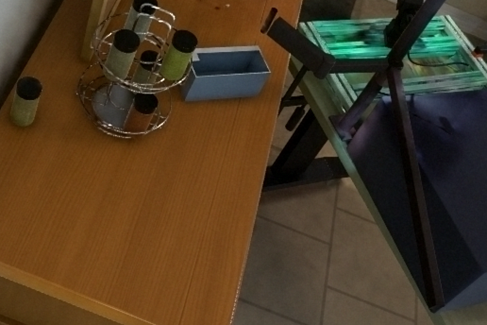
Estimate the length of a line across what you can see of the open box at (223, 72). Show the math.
Real size ≈ 10.3 cm
Opposite edges: (222, 47), (225, 98)
Size in the image = sqrt((225 - 222)^2 + (98 - 47)^2) = 51 px
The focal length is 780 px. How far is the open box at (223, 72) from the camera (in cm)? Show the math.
Depth = focal length * real size / size in the image = 780 * 10.3 / 51 = 157.5 cm
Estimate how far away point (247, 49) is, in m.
1.577
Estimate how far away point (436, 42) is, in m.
2.055
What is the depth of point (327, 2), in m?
3.373
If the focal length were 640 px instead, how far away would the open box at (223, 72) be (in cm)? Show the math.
Depth = focal length * real size / size in the image = 640 * 10.3 / 51 = 129.3 cm
